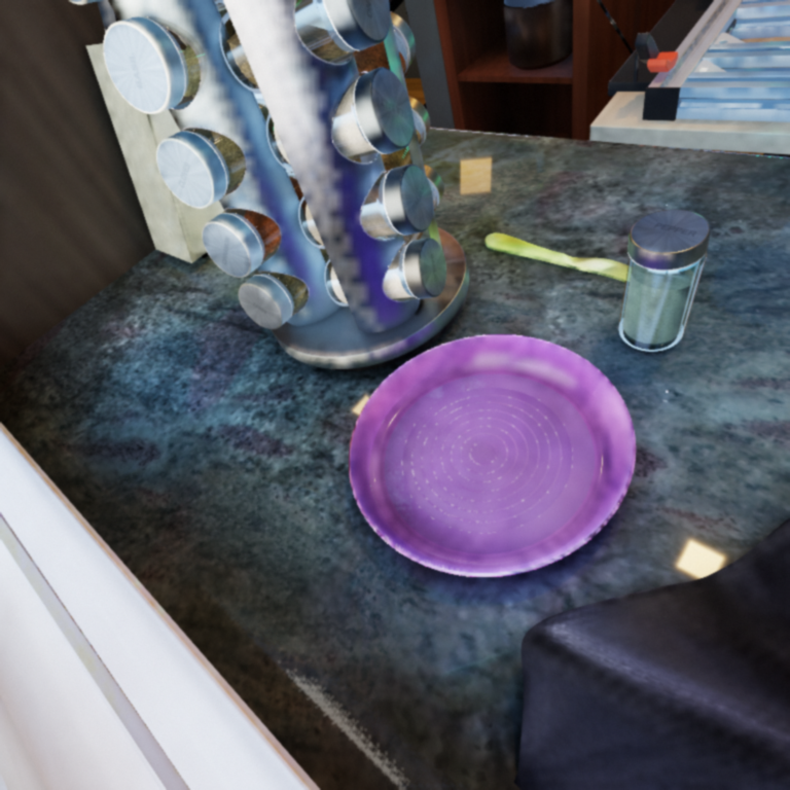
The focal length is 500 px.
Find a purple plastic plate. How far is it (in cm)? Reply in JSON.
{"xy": [530, 438], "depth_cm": 34.6}
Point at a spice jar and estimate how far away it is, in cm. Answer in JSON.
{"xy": [186, 152], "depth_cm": 30.6}
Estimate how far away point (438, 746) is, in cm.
25.3
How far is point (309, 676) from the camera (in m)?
0.290
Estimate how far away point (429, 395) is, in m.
0.393
